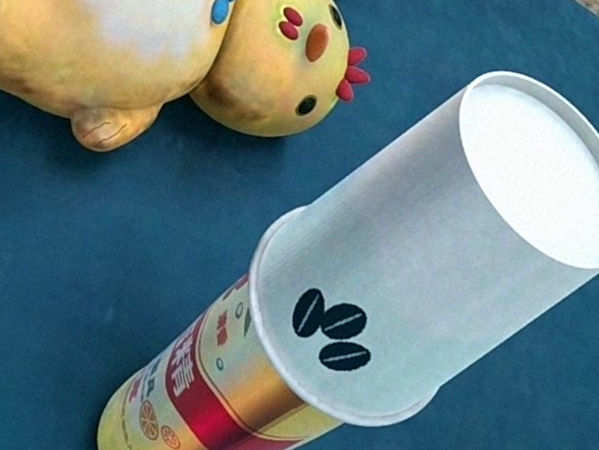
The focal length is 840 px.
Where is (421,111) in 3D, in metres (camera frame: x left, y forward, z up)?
(-0.083, 0.578, 0.077)

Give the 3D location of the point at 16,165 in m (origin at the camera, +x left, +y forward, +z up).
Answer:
(0.131, 0.394, 0.027)

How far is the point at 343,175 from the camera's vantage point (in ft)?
1.669

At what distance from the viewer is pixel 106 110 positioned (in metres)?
0.372

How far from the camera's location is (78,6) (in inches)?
13.32

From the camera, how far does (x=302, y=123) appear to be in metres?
0.443

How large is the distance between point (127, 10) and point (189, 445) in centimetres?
17.4

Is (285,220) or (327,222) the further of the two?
(285,220)

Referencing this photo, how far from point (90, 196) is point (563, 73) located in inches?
17.78

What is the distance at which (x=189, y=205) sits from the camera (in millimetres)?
437

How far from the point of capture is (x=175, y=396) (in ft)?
0.952

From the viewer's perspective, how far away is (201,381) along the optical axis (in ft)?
0.897

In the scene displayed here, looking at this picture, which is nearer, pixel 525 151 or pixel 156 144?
pixel 525 151

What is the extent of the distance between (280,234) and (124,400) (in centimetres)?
13.1

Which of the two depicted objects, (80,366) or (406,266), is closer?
(406,266)

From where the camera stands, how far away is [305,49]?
1.326 feet

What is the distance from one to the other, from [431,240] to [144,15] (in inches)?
8.11
